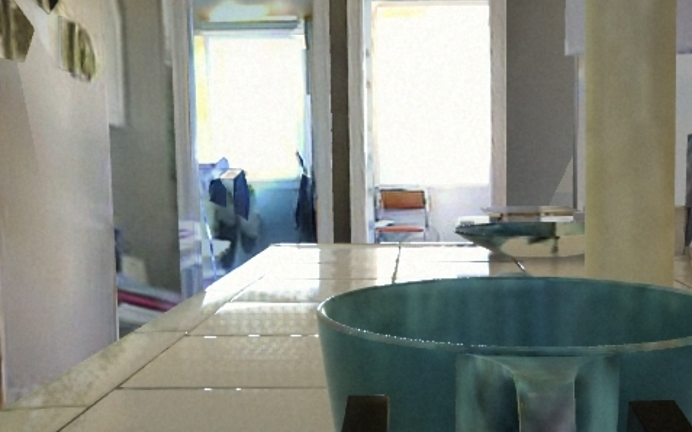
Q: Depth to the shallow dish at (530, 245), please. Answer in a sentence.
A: I'd estimate 0.829 m.
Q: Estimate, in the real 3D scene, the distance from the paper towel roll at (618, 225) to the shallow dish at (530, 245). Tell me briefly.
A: Roughly 0.281 m in a straight line.
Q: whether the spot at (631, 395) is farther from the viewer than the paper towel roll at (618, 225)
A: no
